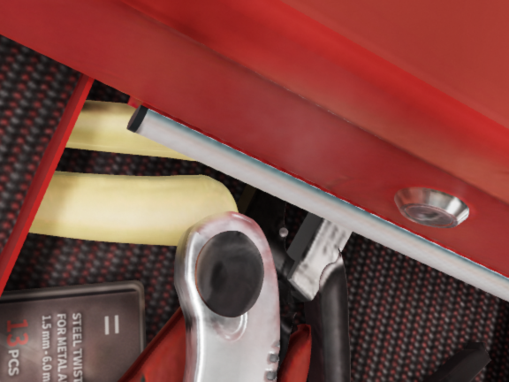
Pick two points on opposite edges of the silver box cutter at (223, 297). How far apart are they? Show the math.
Real size ≈ 3.5 cm
Edge pixels: (178, 299), (279, 295)
Size in pixels = √((279 - 178)² + (299 - 295)²) = 101 px
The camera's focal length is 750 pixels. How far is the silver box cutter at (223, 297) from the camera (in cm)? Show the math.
Distance = focal length × real size / size in pixels = 750 × 3.5 / 101 = 26.0 cm
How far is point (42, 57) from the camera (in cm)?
23.5
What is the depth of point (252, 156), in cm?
22.3
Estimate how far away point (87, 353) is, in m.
0.25
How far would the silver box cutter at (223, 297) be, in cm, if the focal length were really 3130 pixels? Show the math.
Distance = focal length × real size / size in pixels = 3130 × 3.5 / 101 = 108.5 cm
